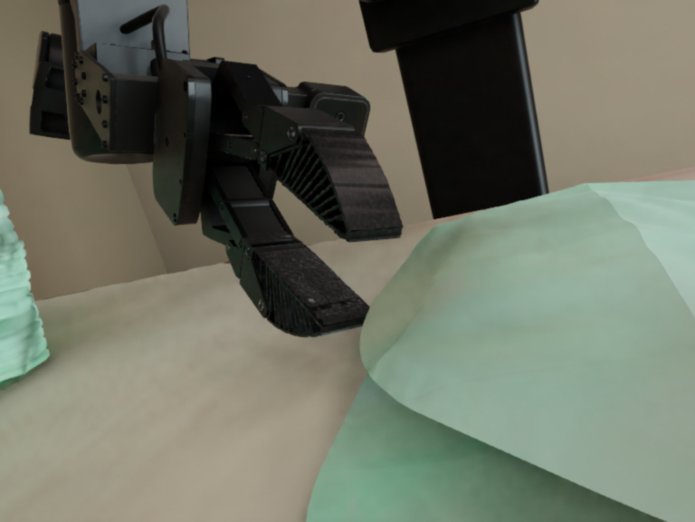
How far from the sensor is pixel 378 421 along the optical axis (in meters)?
0.181

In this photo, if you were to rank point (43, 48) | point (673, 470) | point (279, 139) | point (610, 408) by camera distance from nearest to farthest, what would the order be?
point (673, 470) → point (610, 408) → point (279, 139) → point (43, 48)

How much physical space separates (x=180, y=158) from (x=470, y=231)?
15.4 centimetres

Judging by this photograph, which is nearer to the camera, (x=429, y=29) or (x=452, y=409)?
(x=452, y=409)

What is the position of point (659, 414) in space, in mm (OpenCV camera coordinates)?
(60, 29, 104)

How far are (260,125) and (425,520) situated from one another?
164 millimetres

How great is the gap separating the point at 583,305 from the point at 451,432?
0.054m

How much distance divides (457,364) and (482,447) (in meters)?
0.024

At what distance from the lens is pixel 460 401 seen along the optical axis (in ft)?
0.442

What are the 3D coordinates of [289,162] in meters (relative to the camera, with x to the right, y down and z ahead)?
(-0.023, -0.039, 0.215)

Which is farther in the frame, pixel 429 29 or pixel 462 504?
pixel 429 29

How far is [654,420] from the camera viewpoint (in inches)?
4.04

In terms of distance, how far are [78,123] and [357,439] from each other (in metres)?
0.360

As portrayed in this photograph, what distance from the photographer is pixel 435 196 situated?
70.6 centimetres

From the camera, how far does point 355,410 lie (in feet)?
0.630

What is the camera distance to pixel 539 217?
0.890 feet

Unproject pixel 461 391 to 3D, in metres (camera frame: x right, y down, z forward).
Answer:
(0.029, 0.033, 0.138)

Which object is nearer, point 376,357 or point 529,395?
point 529,395

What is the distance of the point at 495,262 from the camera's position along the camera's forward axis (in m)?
0.206

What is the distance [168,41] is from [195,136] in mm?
179

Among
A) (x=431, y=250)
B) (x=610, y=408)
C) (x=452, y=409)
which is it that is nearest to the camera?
(x=610, y=408)

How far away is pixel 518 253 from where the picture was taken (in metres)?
0.209

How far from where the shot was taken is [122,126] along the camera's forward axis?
30.8cm
